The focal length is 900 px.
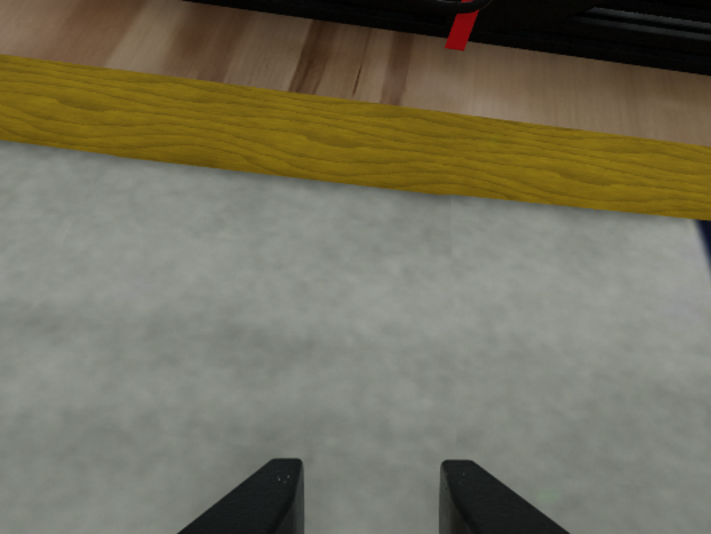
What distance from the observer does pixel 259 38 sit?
18.24 inches

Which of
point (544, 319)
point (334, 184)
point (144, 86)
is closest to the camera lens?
point (544, 319)

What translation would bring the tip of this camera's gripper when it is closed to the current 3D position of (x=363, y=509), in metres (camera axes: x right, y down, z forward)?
(-0.001, 0.008, 0.027)

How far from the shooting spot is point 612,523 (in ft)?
0.480

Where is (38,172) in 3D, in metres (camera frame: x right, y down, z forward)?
(-0.069, -0.021, 0.198)

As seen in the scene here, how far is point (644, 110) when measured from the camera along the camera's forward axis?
444mm

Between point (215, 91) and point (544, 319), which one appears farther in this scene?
point (215, 91)

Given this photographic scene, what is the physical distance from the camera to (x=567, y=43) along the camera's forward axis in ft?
1.541

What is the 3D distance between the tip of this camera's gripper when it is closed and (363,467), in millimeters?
33

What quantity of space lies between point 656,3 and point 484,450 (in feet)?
1.389

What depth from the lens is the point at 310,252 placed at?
186mm

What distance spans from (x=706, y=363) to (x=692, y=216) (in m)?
0.057

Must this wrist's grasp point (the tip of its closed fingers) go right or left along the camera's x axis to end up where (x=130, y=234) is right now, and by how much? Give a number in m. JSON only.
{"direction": "left", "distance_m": 0.048}

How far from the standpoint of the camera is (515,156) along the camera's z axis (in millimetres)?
230

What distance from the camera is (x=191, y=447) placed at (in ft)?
0.493

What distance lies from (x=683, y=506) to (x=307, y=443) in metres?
0.063

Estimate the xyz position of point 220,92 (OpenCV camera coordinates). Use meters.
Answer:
(-0.036, -0.046, 0.240)

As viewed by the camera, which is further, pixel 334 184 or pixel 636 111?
pixel 636 111

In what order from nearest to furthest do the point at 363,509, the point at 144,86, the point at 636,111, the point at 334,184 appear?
the point at 363,509 < the point at 334,184 < the point at 144,86 < the point at 636,111

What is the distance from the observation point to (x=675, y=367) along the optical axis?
0.171 m

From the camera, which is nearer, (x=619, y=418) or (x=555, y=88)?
(x=619, y=418)

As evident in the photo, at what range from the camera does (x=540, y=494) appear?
149 millimetres

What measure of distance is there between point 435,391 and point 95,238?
3.00 inches

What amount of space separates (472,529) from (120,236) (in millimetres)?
116

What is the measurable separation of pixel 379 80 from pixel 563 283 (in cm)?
27.7

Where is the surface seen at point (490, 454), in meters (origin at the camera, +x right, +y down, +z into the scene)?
(0.023, 0.032, 0.154)
